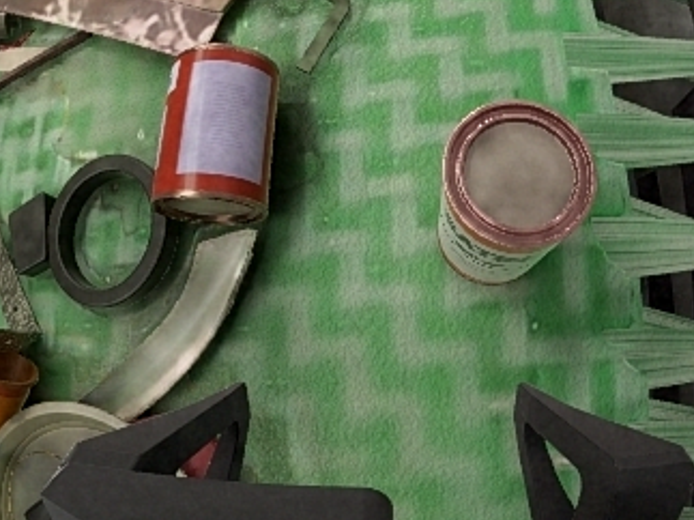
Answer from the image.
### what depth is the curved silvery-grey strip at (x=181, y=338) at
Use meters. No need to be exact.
0.35 meters

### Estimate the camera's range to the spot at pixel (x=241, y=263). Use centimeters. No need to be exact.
34 centimeters

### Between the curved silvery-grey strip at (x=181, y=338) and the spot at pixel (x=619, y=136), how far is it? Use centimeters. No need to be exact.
33 centimeters

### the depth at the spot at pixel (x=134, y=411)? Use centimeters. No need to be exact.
35 centimeters

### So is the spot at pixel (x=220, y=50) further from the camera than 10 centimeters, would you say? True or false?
True

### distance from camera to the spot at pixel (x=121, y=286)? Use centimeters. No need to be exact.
35 centimeters

